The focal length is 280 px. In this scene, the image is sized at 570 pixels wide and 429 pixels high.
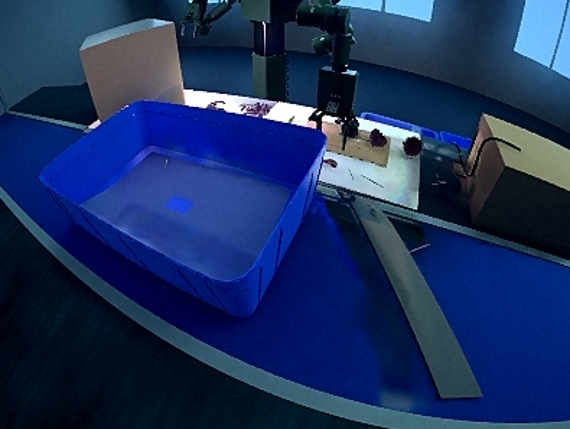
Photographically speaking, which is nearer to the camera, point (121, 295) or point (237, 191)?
point (121, 295)

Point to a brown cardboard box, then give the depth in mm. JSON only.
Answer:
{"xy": [527, 181], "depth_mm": 488}

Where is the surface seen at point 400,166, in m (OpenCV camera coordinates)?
(0.358, -0.145, 0.805)

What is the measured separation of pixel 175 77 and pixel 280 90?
740 mm

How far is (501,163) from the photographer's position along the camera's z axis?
1.691 ft

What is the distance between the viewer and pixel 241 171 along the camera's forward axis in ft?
2.566

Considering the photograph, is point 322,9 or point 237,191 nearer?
point 322,9

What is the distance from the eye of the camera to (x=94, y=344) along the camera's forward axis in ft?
1.381

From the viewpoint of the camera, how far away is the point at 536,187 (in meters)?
0.485

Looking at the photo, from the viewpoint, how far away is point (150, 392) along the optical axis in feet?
1.237

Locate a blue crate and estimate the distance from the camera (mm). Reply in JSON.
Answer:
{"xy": [77, 172], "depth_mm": 648}

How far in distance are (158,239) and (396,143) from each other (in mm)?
804

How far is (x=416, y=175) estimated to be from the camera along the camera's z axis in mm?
778

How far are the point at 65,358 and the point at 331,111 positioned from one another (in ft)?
2.662

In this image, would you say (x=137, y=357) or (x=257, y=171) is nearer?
(x=137, y=357)

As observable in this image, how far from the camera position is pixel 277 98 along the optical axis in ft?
4.891

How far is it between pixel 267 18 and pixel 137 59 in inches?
26.33

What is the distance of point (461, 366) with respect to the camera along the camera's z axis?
0.399m

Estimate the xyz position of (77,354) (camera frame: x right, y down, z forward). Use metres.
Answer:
(-0.411, 0.284, 0.399)
